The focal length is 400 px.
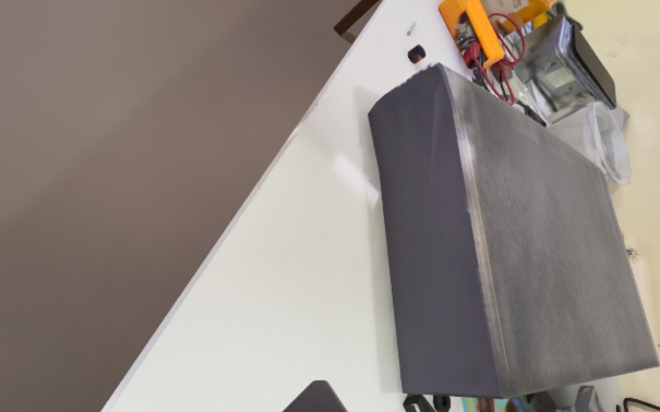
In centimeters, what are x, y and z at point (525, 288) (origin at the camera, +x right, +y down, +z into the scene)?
(15.2, 6.4, 30.6)

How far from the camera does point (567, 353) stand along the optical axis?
318 millimetres

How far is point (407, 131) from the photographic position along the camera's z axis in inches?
13.77

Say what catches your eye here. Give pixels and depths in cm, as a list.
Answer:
- large dark grey box [549, 254]: 35.2 cm
- orange multimeter [455, 4]: 56.7 cm

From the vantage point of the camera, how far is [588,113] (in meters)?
0.633

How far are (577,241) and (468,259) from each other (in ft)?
0.643

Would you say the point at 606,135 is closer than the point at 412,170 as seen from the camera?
No

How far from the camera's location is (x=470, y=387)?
0.869 feet

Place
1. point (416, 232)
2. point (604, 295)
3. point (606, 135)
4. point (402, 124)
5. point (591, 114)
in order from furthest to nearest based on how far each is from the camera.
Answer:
point (606, 135) → point (591, 114) → point (604, 295) → point (402, 124) → point (416, 232)

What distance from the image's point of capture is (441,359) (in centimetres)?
28.6

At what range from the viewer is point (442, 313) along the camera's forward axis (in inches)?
11.50

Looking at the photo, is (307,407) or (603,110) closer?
(307,407)

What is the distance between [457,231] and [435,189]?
0.132 feet

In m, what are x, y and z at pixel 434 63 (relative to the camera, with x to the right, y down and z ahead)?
(0.089, -0.121, 0.337)

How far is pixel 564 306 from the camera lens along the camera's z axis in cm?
34.0

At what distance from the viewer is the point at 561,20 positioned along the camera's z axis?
68.2cm

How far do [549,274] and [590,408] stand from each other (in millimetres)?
275
